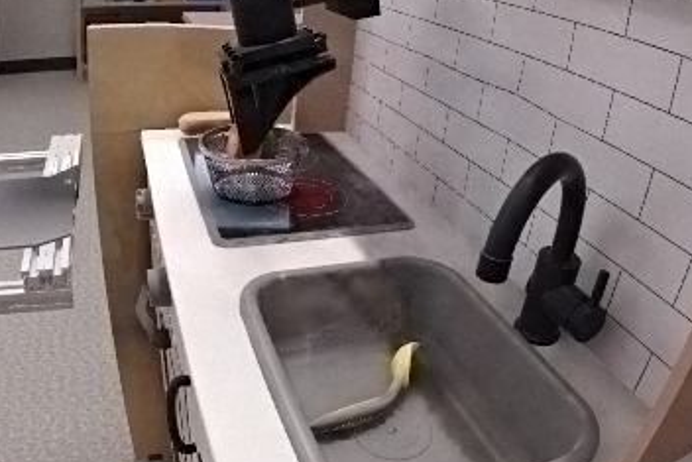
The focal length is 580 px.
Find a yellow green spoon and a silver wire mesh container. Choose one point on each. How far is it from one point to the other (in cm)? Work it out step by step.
Yellow green spoon: pixel (402, 358), depth ≈ 43.2 cm
Silver wire mesh container: pixel (272, 197), depth ≈ 54.9 cm
Offset across the image ≈ 16.8 cm
Depth offset = 54.9 - 43.2 = 11.7 cm
Distance = sqrt(offset across the image^2 + depth offset^2) = sqrt(16.8^2 + 11.7^2) = 20.5 cm
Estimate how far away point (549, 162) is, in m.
0.31
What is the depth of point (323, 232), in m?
0.52
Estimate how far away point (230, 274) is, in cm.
44.7
